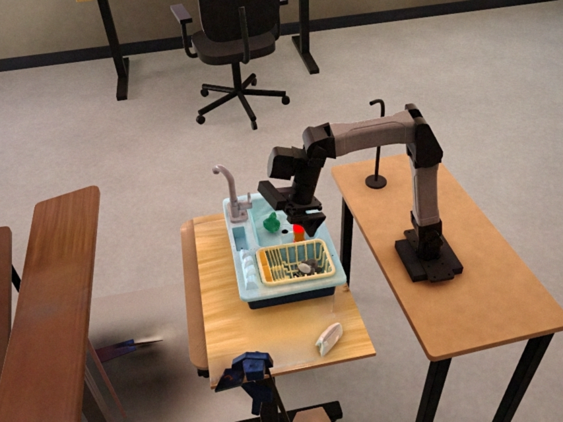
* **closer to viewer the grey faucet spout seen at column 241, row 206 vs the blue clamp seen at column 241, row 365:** the blue clamp
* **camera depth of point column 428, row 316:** 1.33 metres
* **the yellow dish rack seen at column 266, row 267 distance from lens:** 1.32 metres
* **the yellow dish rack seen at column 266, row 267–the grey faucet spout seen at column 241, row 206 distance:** 0.21 metres
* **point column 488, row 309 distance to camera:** 1.34 metres
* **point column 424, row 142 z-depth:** 1.15 metres
